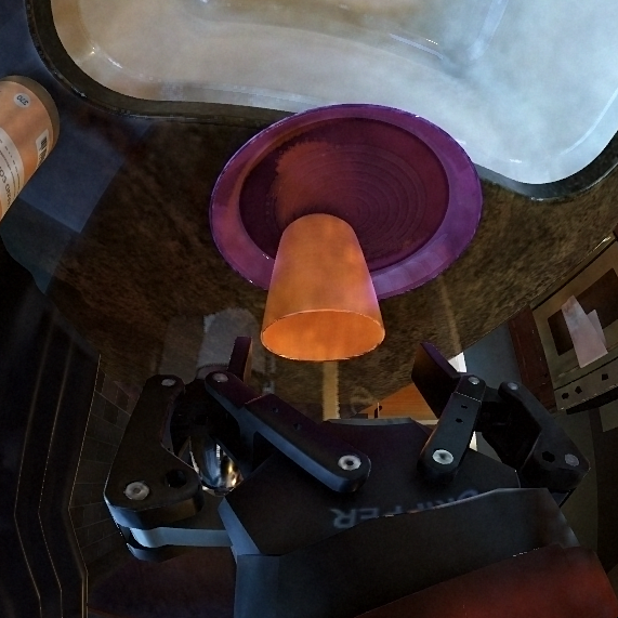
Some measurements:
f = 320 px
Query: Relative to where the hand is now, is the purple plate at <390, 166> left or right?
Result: right
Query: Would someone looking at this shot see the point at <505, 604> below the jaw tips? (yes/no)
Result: yes
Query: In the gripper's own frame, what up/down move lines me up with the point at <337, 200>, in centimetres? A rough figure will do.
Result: up by 8
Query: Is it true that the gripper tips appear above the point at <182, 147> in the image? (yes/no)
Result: no
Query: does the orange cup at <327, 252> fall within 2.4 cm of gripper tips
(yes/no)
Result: no
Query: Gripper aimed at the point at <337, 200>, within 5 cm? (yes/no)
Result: no
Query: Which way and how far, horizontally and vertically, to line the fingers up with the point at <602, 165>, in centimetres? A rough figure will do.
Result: right by 24, up by 14
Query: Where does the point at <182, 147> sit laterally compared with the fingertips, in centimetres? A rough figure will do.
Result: left by 9
